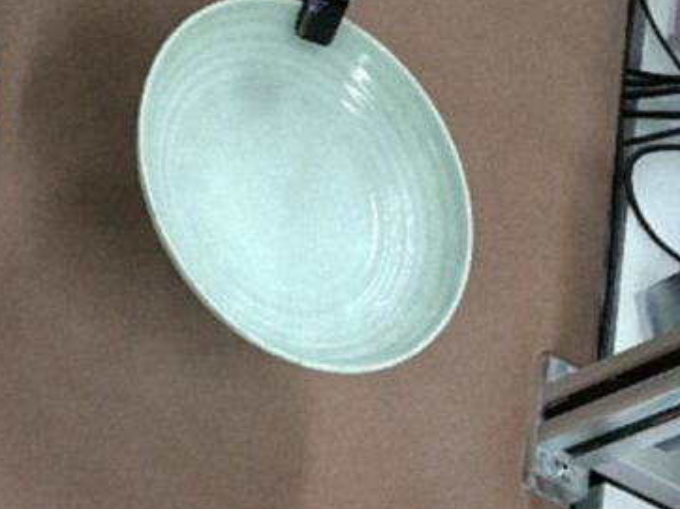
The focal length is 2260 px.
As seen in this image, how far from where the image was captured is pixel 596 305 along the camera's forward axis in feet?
4.520

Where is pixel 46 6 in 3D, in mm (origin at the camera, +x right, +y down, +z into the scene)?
(-156, -132, 1203)

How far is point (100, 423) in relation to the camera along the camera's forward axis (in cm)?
112.9

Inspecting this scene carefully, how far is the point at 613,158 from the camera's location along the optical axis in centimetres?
143.4

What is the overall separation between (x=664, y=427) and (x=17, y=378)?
36.5cm

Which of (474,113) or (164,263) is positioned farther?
(474,113)

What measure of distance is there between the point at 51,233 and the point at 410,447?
240 millimetres

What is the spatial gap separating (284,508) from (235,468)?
3.5 centimetres

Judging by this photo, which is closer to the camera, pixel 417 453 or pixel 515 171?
pixel 417 453

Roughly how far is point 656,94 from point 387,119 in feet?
1.178

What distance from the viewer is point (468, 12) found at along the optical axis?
1401 millimetres

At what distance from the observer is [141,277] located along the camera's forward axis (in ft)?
3.863

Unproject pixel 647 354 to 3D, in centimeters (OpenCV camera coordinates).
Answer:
(16.7, 5.4, 124.2)

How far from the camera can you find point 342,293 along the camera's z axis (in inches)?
44.47

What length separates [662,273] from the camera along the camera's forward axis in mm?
1442

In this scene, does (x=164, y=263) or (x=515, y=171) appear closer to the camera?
(x=164, y=263)

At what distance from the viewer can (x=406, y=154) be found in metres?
1.177
